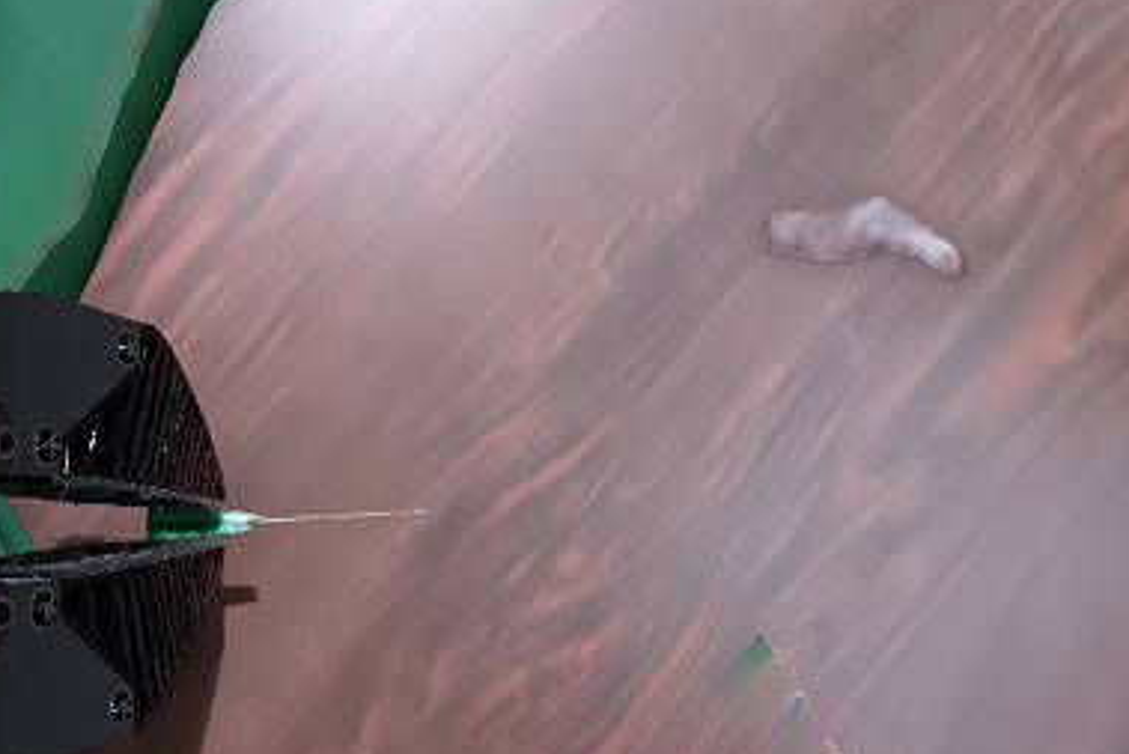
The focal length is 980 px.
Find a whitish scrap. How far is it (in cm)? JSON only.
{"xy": [835, 233], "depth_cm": 26.0}
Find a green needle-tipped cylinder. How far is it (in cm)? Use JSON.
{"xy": [198, 526], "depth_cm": 19.6}
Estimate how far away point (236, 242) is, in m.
0.230
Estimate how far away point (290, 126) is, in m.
0.232
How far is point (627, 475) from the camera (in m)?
0.252
